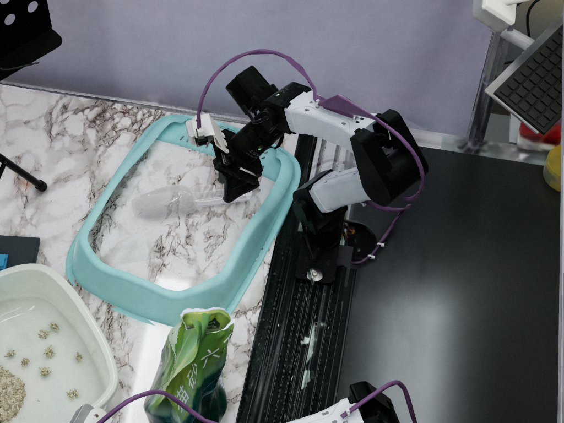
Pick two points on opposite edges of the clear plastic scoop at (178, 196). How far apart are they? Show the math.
Actual span ≈ 5.8 cm
Opposite edges: (176, 184), (181, 215)
Span in the image = √((181 − 176)² + (215 − 184)²) = 31 px
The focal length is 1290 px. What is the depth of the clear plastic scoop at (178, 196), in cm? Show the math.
Depth = focal length × actual span ÷ span in the image = 1290 × 5.8 ÷ 31 = 241.4 cm
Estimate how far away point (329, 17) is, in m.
2.360
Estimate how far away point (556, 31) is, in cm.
220.3
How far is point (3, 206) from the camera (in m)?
2.388
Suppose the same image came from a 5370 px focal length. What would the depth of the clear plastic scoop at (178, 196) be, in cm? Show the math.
Depth = focal length × actual span ÷ span in the image = 5370 × 5.8 ÷ 31 = 1004.7 cm
